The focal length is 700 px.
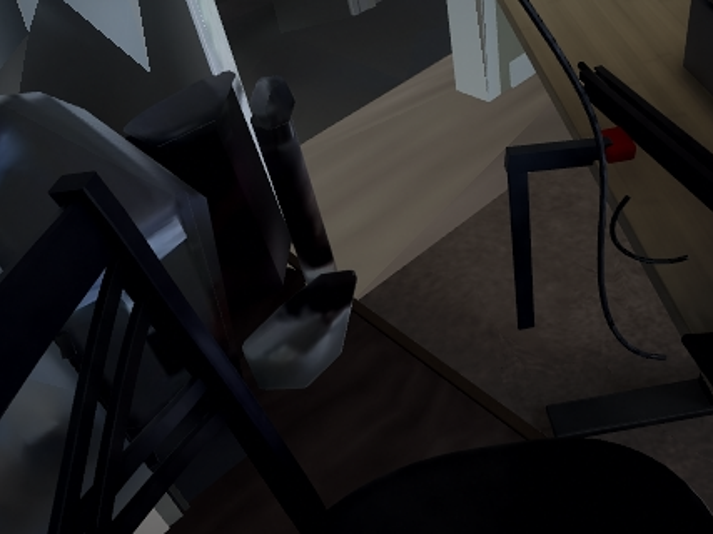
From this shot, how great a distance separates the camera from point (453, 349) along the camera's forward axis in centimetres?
153.4

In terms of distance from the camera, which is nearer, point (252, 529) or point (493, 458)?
point (493, 458)

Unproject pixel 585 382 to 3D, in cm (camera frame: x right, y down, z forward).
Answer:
(46.0, 23.4, 140.2)

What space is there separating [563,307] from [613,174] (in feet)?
3.141

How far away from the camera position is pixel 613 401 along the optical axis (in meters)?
1.338

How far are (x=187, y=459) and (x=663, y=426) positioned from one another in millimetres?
969

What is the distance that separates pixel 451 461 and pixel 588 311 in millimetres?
847

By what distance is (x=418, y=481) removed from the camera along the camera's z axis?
0.791m

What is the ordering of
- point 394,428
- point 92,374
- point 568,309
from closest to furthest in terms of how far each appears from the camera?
point 92,374 < point 394,428 < point 568,309

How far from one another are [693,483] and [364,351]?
705 mm

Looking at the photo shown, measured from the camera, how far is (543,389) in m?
1.411

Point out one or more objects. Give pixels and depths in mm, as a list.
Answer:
- chair (44, 279): 550 mm

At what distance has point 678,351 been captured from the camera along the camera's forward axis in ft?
4.636

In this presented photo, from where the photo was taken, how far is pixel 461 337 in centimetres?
155.4

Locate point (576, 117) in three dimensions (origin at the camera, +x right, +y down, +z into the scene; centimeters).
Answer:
(22.9, -15.5, 72.4)

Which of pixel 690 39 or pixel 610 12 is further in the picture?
pixel 610 12

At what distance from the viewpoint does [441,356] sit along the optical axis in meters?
1.527

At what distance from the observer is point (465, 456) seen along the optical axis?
80.6 cm
